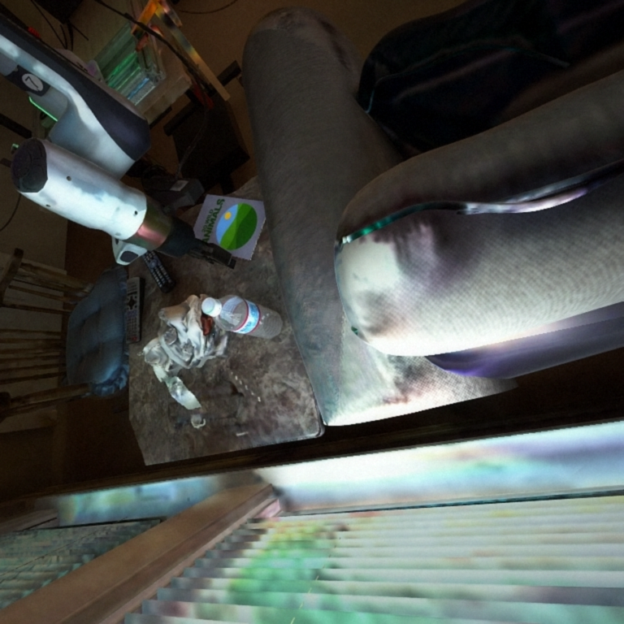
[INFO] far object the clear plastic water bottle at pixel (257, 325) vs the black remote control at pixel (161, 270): The black remote control
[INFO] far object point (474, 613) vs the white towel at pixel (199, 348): The white towel at pixel (199, 348)
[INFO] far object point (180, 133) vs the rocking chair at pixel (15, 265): Point (180, 133)
